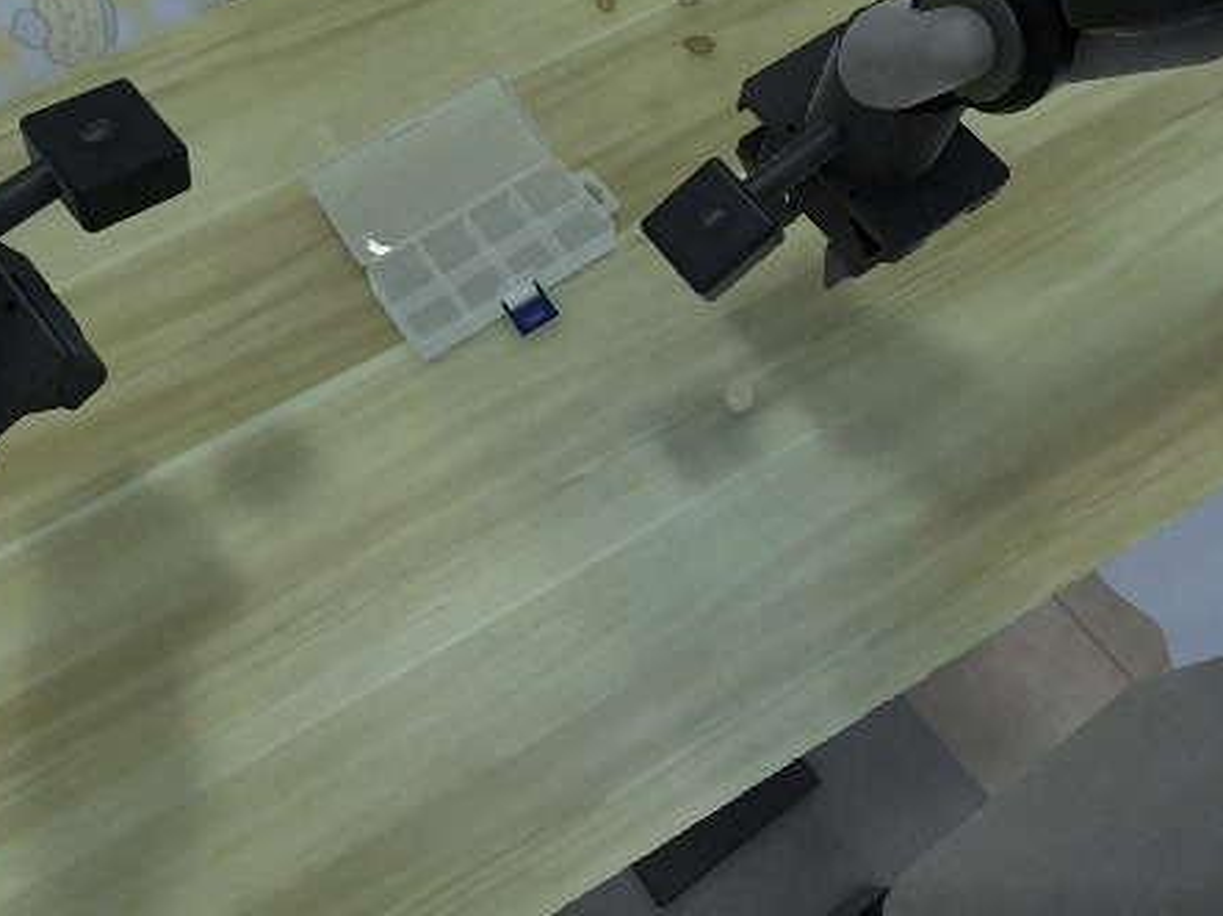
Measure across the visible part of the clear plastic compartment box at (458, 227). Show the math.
Actual span ≈ 13.9 cm
Opposite edges: (371, 280), (564, 163)
Span in pixels = sqrt((564 - 371)^2 + (280 - 163)^2) = 226 px
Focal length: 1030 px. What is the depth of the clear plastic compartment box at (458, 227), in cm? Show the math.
Depth = focal length * actual span / span in pixels = 1030 * 13.9 / 226 = 63.3 cm
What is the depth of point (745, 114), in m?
0.663
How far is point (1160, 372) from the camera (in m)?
0.586
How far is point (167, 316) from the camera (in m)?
0.614
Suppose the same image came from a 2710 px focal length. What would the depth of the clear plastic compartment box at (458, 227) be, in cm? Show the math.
Depth = focal length * actual span / span in pixels = 2710 * 13.9 / 226 = 166.7 cm
